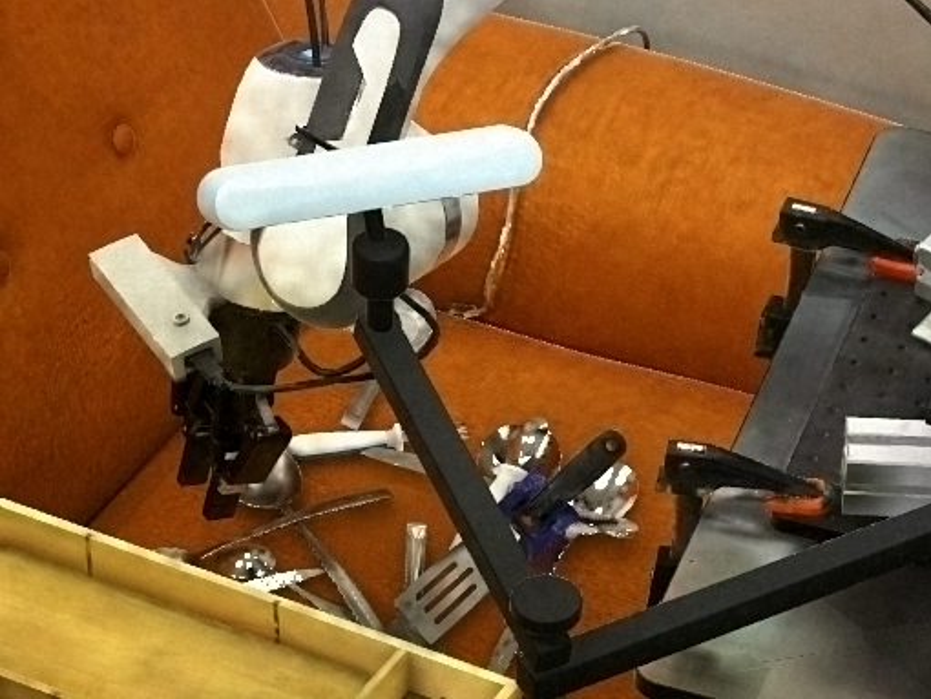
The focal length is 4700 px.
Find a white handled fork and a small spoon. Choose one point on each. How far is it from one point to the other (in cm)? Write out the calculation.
White handled fork: at (314, 449), depth ≈ 349.2 cm
Small spoon: at (247, 553), depth ≈ 340.1 cm
Gap in the image plane ≈ 8.4 cm
Depth gap = 349.2 - 340.1 = 9.1 cm
Distance = sqrt(gap in the image plane^2 + depth gap^2) = sqrt(8.4^2 + 9.1^2) = 12.4 cm
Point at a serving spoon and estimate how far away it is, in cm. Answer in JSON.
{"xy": [285, 521], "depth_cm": 342.0}
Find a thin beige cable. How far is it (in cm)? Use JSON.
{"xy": [459, 309], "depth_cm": 365.5}
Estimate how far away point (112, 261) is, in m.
3.196
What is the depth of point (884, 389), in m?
3.070
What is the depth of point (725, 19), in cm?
371.5
